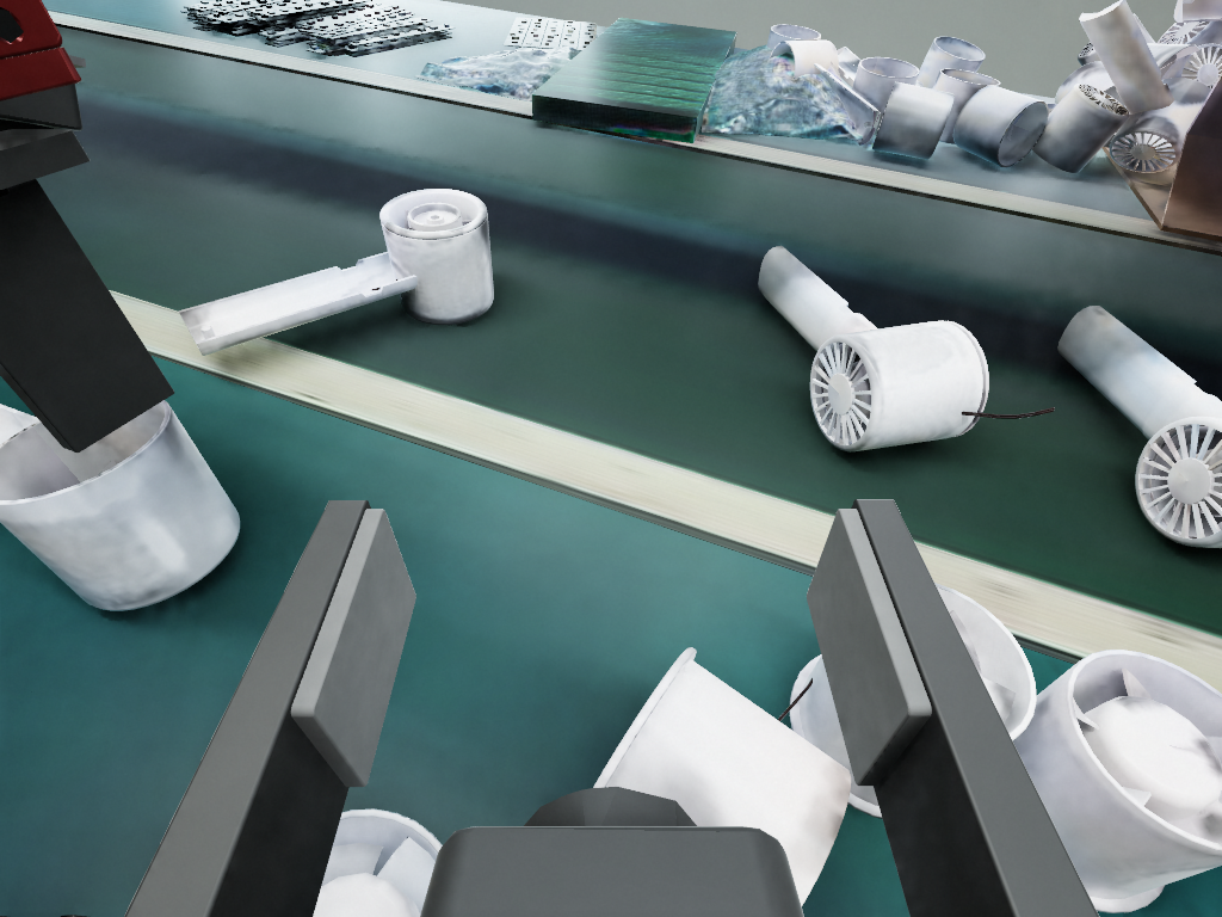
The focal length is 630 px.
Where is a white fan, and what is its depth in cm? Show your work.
Pixel: (452, 264)
Opposite edges: (224, 297), (491, 264)
Apparent size = sqrt((491 - 224)**2 + (297 - 264)**2) = 269 px
Physical size ~ 13.7 cm
Distance = focal length * physical size / apparent size = 630 * 13.7 / 269 = 32.1 cm
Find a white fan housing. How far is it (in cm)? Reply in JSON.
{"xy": [908, 389], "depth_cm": 27.5}
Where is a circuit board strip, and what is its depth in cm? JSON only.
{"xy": [387, 10], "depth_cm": 80.9}
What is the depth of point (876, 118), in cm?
60.2
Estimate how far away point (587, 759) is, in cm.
20.1
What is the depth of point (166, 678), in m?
0.211
